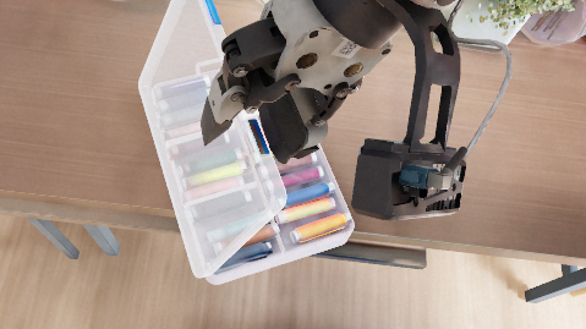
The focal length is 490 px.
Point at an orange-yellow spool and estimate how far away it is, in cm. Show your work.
Location: (318, 229)
Edge pixels: (291, 237), (351, 217)
Size in pixels = √((351 - 291)² + (237 - 217)²) = 63 px
Actual size ≈ 6.5 cm
Distance = focal length × actual size / size in pixels = 490 × 6.5 / 63 = 50.6 cm
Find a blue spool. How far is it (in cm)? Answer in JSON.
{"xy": [311, 196], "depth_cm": 49.8}
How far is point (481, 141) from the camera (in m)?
0.590
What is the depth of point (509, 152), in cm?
58.7
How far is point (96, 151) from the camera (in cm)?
54.7
